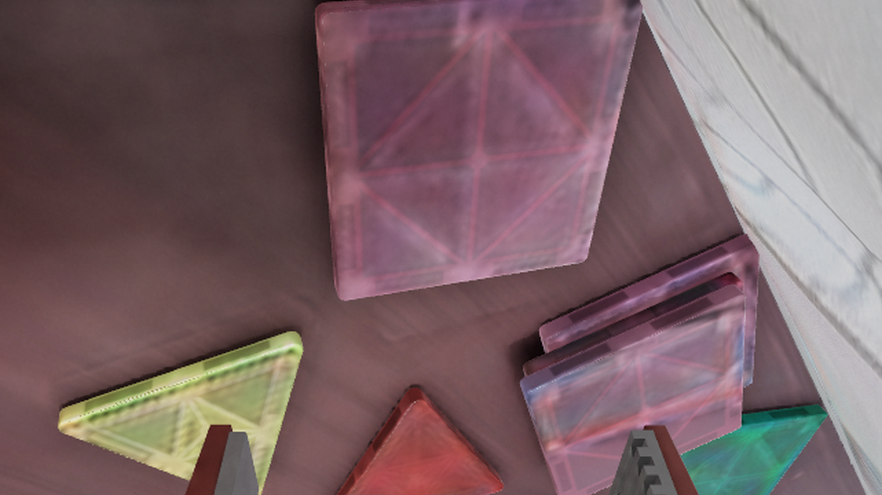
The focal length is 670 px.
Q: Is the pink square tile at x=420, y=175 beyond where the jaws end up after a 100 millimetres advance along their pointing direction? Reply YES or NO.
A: NO
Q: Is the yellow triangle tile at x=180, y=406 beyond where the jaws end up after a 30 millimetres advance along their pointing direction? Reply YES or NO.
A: YES
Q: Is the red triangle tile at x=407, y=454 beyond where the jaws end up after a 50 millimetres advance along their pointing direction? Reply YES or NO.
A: YES
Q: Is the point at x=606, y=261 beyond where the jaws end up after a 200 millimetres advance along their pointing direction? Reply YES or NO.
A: NO
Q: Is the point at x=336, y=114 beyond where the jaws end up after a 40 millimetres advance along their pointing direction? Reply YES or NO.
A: YES
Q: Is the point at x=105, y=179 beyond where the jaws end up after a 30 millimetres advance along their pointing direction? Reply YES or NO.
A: YES
